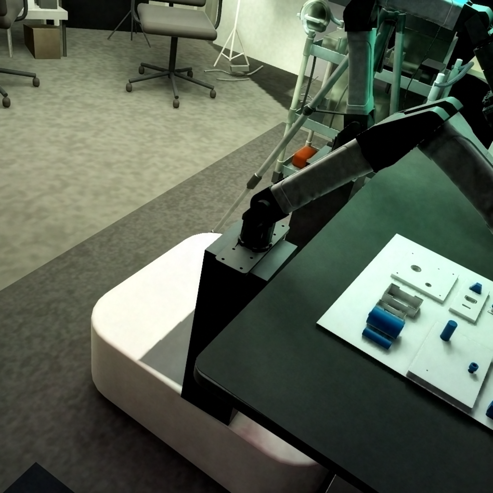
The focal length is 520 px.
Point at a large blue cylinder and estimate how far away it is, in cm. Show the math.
Pixel: (380, 321)
Edge pixels: (380, 330), (389, 313)
Size in pixels = √((389 − 380)² + (330 − 313)²) = 19 px
Actual size ≈ 3.3 cm
Distance from the camera = focal length × actual size / size in pixels = 520 × 3.3 / 19 = 90.3 cm
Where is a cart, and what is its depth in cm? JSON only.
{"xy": [313, 48], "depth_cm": 235.3}
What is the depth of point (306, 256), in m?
1.046
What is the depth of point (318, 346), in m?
0.858
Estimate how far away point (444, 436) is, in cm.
76.0
